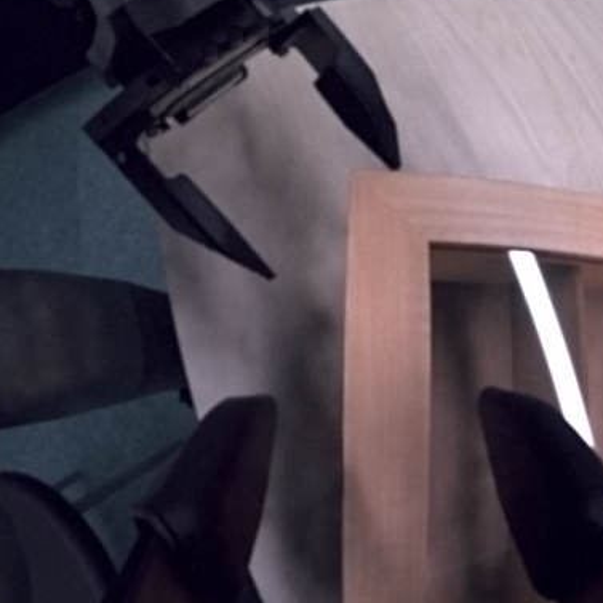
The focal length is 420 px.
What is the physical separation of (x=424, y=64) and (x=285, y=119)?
9.8 cm

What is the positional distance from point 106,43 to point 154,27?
43 millimetres

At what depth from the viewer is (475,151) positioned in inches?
8.53

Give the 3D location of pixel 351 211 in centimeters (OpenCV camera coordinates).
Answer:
(1.4, -2.7, 12.3)

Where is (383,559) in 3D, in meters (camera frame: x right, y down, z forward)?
(0.021, 0.070, 0.098)

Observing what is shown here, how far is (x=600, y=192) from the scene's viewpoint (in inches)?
7.96

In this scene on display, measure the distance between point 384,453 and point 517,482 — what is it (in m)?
0.043

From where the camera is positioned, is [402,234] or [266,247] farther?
[266,247]

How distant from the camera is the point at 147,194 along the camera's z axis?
139 millimetres

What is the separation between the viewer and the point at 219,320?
0.211m

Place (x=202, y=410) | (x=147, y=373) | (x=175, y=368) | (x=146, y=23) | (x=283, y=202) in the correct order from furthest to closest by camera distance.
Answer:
(x=175, y=368) > (x=147, y=373) > (x=283, y=202) > (x=202, y=410) > (x=146, y=23)

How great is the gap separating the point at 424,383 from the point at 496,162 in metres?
0.167

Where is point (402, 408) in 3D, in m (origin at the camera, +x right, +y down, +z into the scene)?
(0.027, 0.029, 0.107)

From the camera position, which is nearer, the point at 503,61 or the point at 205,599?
the point at 205,599

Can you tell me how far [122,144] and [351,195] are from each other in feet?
0.260

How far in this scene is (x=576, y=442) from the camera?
56mm

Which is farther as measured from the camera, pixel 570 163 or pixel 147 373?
pixel 147 373

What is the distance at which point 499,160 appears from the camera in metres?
0.214

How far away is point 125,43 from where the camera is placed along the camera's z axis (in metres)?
0.119

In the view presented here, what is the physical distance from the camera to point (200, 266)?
0.719 feet

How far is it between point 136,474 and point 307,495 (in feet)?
1.861

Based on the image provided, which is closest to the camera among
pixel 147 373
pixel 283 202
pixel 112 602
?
pixel 112 602

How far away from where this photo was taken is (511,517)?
0.220 feet
